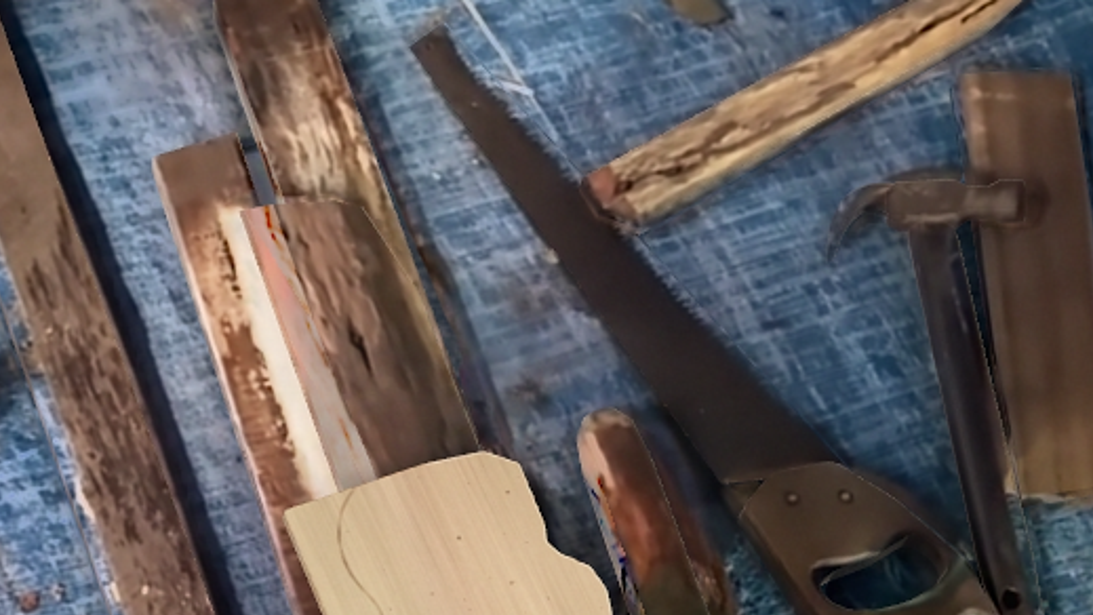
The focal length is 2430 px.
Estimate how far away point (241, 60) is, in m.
1.452
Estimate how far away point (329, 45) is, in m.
1.465
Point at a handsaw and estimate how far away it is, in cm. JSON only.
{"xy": [738, 413], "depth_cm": 141.4}
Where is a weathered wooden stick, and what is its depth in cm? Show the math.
Pixel: (792, 97)
Opposite edges: (783, 67), (819, 130)
Size in pixels = sqrt((819 - 783)^2 + (130 - 67)^2) = 73 px
Real size ≈ 4.5 cm
Distance from the camera = focal length * real size / size in pixels = 2430 * 4.5 / 73 = 149.8 cm
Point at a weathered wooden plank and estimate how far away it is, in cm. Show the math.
Pixel: (338, 266)
Opposite edges: (290, 355), (425, 307)
Size in pixels = sqrt((425 - 290)^2 + (355 - 307)^2) = 143 px
Real size ≈ 8.2 cm
Distance from the camera = focal length * real size / size in pixels = 2430 * 8.2 / 143 = 139.3 cm
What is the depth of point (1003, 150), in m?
1.506
